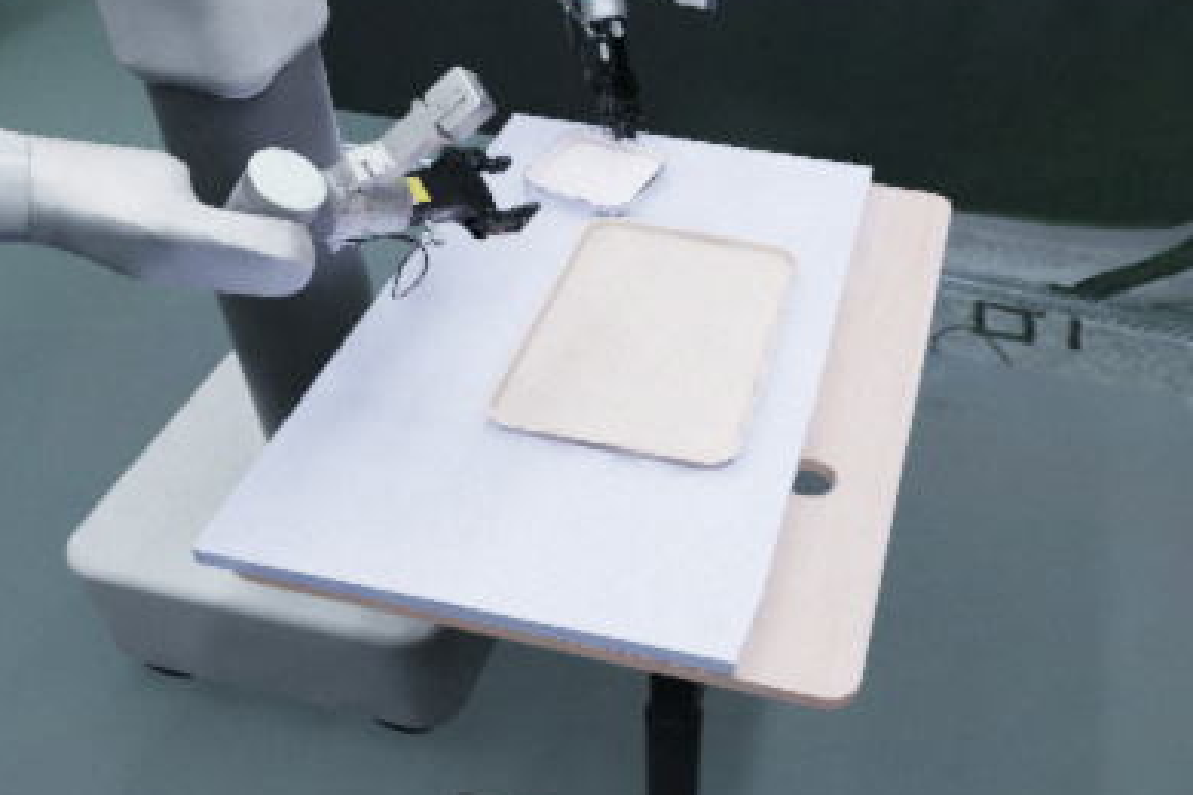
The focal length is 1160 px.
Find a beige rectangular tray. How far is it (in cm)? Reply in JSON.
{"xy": [622, 350], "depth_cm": 124.0}
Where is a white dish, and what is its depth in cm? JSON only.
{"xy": [576, 166], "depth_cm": 149.5}
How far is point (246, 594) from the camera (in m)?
1.43
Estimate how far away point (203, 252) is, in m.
0.84
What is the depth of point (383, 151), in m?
0.94
